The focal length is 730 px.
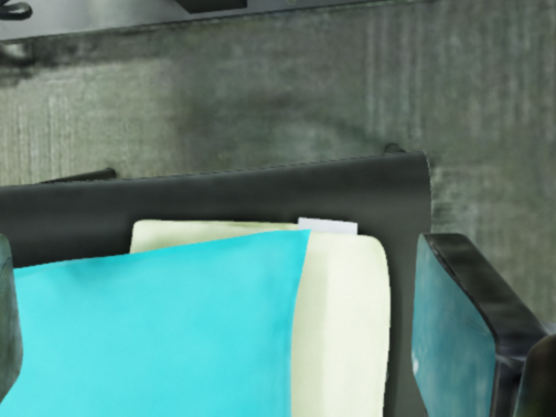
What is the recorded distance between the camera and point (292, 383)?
55.7 cm

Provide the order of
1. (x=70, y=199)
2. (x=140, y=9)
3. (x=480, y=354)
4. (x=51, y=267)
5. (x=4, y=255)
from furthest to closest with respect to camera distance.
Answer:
(x=140, y=9) > (x=70, y=199) > (x=51, y=267) > (x=4, y=255) > (x=480, y=354)

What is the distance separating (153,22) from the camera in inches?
36.43

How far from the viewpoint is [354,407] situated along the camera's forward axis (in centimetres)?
55.1

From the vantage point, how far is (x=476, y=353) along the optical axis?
0.242 feet

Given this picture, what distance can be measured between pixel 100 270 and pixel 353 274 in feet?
0.602

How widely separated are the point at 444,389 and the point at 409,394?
49.9cm

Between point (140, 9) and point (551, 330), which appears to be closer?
point (551, 330)

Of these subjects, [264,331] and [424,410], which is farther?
[424,410]

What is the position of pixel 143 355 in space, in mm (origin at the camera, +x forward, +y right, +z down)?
(482, -89, 98)

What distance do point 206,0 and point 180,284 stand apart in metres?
0.466

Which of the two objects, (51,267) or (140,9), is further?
(140,9)

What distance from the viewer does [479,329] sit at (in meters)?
0.073

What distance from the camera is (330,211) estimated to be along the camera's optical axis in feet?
1.848

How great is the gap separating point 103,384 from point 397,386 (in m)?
0.226

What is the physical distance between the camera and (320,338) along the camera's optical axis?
54.9cm

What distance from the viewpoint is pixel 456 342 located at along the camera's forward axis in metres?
0.081

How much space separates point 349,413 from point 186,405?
137 mm

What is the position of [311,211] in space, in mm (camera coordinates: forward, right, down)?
(566, 26, 2)

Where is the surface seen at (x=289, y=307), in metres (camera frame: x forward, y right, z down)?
(0.506, 0.008, 0.069)

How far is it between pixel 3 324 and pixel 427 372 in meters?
0.058

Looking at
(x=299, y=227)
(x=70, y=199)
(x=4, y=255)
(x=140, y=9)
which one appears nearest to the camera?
(x=4, y=255)

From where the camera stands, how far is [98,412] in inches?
18.97
